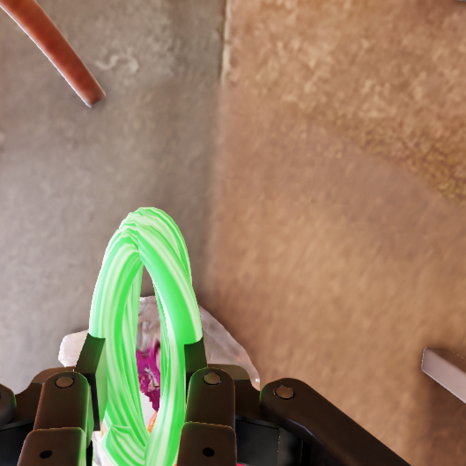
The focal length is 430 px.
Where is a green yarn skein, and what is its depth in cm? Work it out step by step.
Pixel: (134, 240)
Endpoints: (105, 346), (201, 337)
Size in pixels = sqrt((201 - 105)^2 + (346 - 337)^2) = 96 px
True size ≈ 3.2 cm
Depth = focal length * true size / size in pixels = 430 * 3.2 / 96 = 14.3 cm
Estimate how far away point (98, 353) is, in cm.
13.4
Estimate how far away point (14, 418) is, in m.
0.110
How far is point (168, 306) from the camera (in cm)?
13.8
